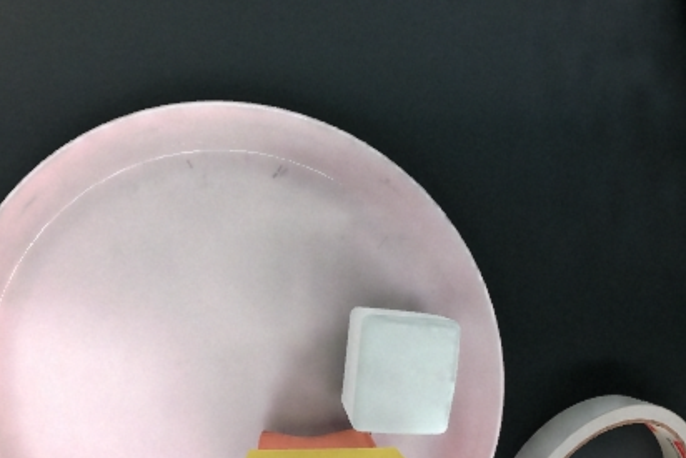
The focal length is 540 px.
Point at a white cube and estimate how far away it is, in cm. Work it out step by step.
Pixel: (383, 357)
Endpoints: (394, 432), (406, 311)
Apparent size = sqrt((406 - 394)^2 + (432 - 311)^2) = 122 px
Real size ≈ 3.4 cm
Depth = focal length * real size / apparent size = 540 * 3.4 / 122 = 15.0 cm
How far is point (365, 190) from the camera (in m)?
0.17
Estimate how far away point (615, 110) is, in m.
0.18
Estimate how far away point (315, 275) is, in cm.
17.6
